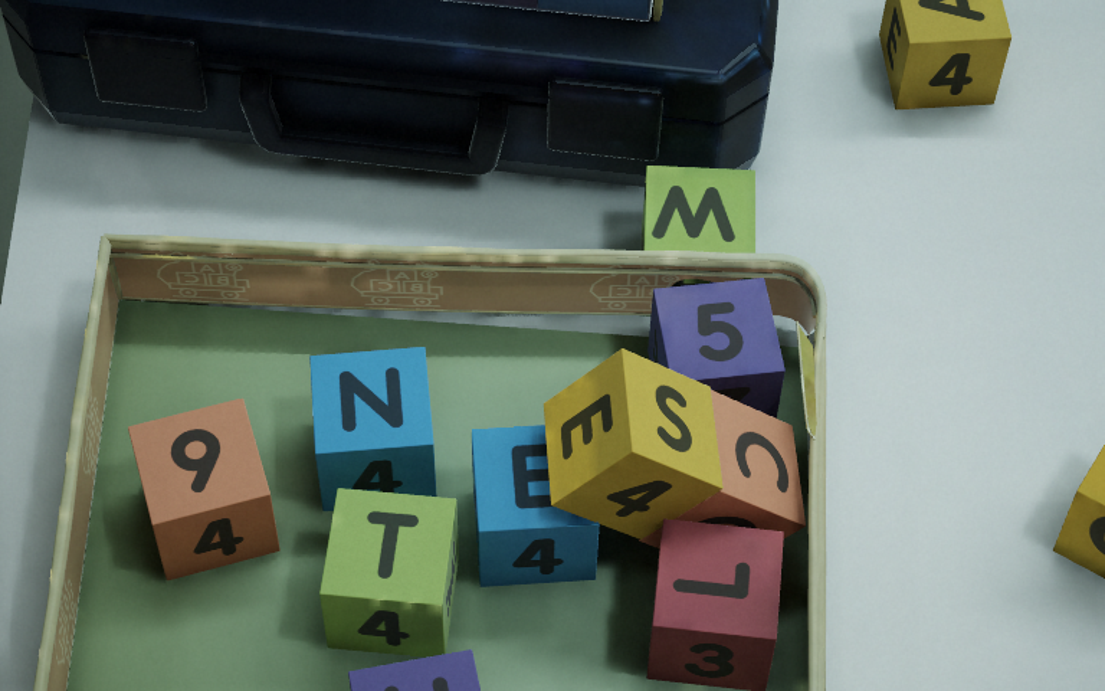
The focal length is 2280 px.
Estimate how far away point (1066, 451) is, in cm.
100.7
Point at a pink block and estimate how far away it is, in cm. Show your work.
Position in the image: (722, 616)
Edges: (708, 686), (725, 525)
Apparent span = √((725 − 708)² + (686 − 525)²) = 162 px
Physical span ≈ 6.8 cm
Depth = focal length × physical span ÷ apparent span = 2280 × 6.8 ÷ 162 = 95.7 cm
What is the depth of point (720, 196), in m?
1.022
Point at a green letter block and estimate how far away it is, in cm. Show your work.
Position in the image: (720, 219)
Edges: (643, 207), (755, 211)
Apparent span = √((755 − 643)² + (211 − 207)²) = 112 px
Physical span ≈ 5.0 cm
Depth = focal length × physical span ÷ apparent span = 2280 × 5.0 ÷ 112 = 101.8 cm
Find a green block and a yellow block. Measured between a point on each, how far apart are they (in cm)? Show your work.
Green block: pixel (369, 572), depth ≈ 91.2 cm
Yellow block: pixel (638, 454), depth ≈ 88.6 cm
Gap in the image plane ≈ 11.7 cm
Depth gap = 91.2 − 88.6 = 2.6 cm
Total distance = √(gap in the image plane² + depth gap²) = √(11.7² + 2.6²) = 12.0 cm
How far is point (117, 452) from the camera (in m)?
0.998
